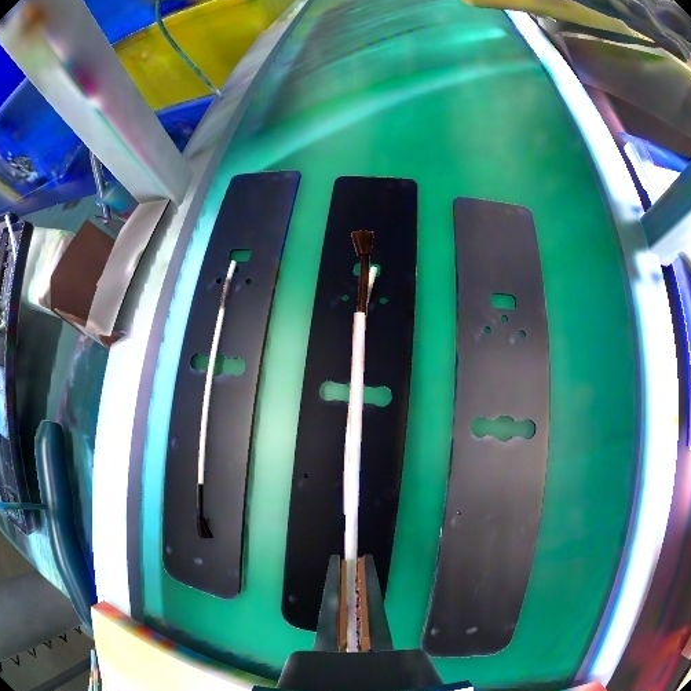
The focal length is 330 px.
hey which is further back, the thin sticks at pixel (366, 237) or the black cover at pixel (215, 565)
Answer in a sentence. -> From the camera's viewpoint, the farther of the thin sticks at pixel (366, 237) and the black cover at pixel (215, 565) is the black cover.
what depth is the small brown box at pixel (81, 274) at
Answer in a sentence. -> The small brown box at pixel (81, 274) sits 10.5 inches from the camera.
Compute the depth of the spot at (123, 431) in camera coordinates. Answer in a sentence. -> From the viewpoint of this photo, the spot at (123, 431) is 8.5 inches away.
